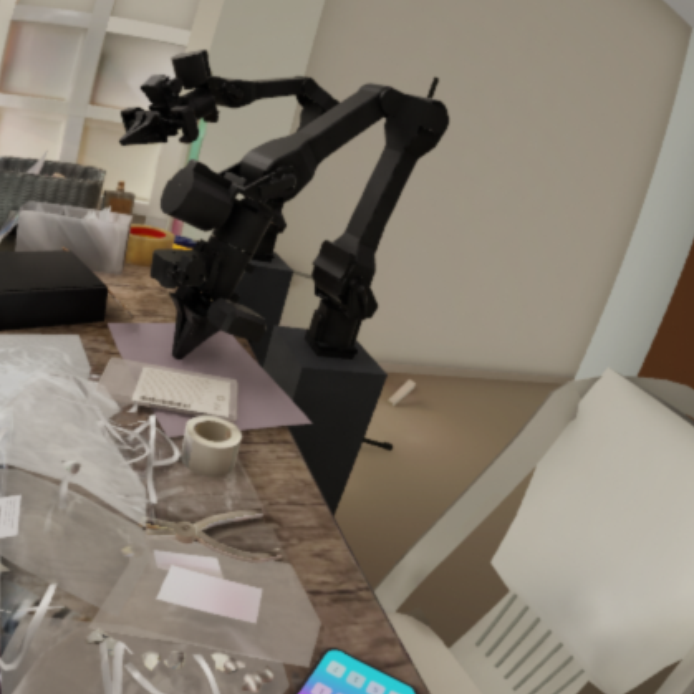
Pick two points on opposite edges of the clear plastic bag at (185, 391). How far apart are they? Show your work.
True size ~ 15.2 cm
Opposite edges: (101, 376), (236, 401)
Size in the image = sqrt((236 - 101)**2 + (401 - 376)**2) = 137 px
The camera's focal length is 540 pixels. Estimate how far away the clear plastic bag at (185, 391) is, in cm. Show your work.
Distance from the camera = focal length * true size / size in the image = 540 * 15.2 / 137 = 59.9 cm
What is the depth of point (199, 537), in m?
0.40
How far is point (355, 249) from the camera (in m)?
0.73
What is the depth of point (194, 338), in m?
0.65
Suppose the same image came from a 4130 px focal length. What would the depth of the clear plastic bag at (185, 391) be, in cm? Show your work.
Distance from the camera = focal length * true size / size in the image = 4130 * 15.2 / 137 = 458.2 cm
